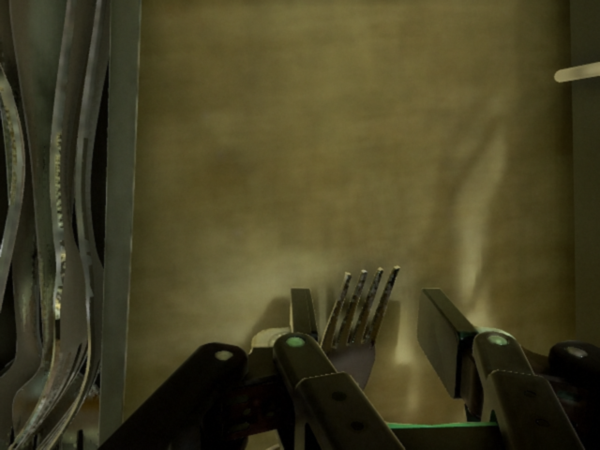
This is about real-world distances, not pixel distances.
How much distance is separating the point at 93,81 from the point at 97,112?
0.035 ft

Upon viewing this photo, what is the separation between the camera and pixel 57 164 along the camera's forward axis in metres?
0.130

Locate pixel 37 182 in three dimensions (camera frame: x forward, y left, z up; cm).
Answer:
(13.7, 8.0, 1.3)

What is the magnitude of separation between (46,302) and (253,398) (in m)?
0.078

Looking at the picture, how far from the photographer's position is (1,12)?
132 millimetres

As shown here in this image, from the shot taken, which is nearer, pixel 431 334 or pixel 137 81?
pixel 137 81

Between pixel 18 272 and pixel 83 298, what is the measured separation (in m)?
0.023

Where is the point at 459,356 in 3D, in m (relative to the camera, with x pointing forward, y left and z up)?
(0.130, -0.046, -0.038)

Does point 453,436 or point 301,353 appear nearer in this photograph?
point 453,436

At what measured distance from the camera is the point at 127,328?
0.417ft

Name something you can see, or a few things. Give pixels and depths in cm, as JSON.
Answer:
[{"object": "fork", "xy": [347, 355], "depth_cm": 18.4}]

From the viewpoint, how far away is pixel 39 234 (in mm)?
139

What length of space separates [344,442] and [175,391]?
0.039 metres

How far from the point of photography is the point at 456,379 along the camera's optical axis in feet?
0.432

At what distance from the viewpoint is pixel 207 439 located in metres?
0.115

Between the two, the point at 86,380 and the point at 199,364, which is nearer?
the point at 199,364

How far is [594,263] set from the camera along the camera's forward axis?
0.528ft

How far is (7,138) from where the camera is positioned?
5.42 inches
